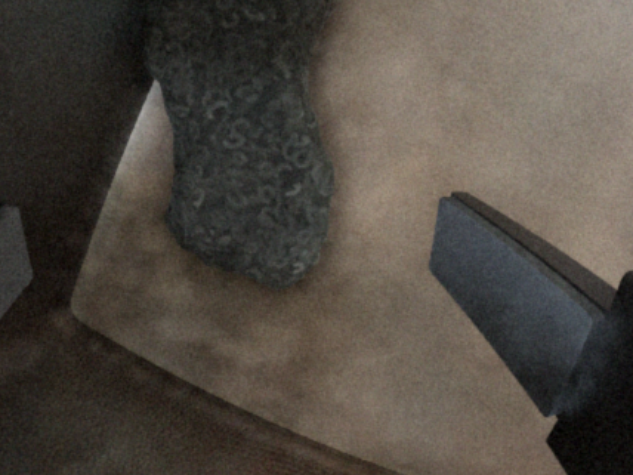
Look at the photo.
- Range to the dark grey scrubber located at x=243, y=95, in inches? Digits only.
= 4.5
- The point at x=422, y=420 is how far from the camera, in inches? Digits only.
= 6.8
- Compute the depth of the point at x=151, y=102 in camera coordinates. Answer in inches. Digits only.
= 5.6
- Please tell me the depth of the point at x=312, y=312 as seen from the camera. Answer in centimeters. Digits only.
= 16.1
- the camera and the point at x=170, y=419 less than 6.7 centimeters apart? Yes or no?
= no
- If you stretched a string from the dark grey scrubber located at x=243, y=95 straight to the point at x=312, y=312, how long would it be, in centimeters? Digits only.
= 8.6
